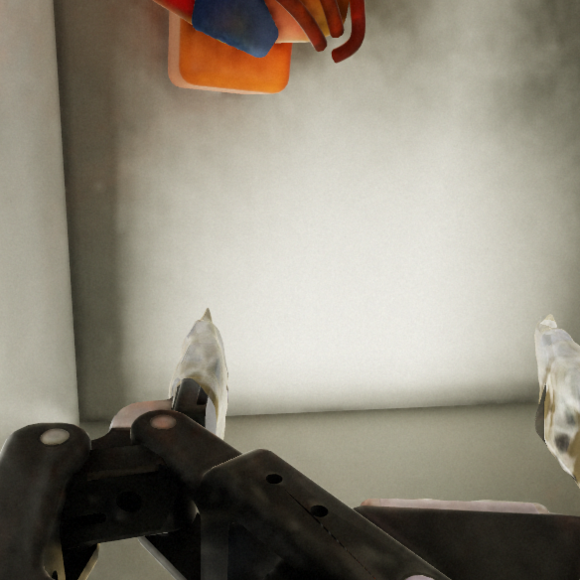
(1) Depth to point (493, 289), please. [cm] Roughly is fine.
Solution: 49
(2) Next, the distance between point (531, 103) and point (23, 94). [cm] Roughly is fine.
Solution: 35
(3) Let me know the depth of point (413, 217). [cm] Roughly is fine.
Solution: 46
